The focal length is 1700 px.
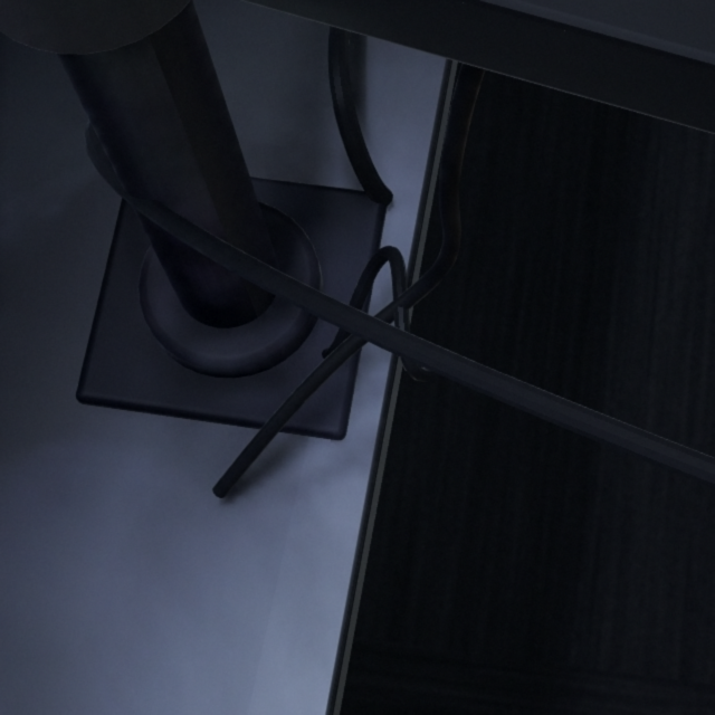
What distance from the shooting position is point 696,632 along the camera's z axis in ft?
3.842

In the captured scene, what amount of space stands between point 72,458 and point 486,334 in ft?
2.734

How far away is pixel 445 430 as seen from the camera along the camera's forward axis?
4.047 feet

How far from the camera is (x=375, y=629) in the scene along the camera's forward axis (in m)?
1.188

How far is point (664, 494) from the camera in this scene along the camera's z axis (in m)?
1.206

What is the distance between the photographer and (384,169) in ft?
1.522

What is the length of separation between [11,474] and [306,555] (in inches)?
3.16

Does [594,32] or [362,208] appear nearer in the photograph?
[594,32]

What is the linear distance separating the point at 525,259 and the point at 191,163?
93.9 cm

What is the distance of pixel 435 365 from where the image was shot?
0.293 m

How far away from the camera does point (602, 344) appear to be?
124.7 centimetres

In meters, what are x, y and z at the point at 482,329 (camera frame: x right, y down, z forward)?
(0.092, -0.021, 1.258)

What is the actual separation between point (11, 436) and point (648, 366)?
849 mm

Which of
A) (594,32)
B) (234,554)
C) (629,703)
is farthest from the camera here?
(629,703)

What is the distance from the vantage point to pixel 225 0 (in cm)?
48.6

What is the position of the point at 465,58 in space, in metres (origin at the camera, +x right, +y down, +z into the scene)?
(0.017, -0.047, 0.267)

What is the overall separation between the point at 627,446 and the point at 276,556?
0.581ft

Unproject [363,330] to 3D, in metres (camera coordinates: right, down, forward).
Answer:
(0.001, -0.005, 0.306)

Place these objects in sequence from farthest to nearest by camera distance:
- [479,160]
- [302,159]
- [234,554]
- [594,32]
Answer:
[479,160], [302,159], [234,554], [594,32]

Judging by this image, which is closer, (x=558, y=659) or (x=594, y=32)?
(x=594, y=32)

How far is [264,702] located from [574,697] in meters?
0.780

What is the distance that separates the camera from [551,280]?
126.7 centimetres

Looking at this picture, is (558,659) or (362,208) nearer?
(362,208)
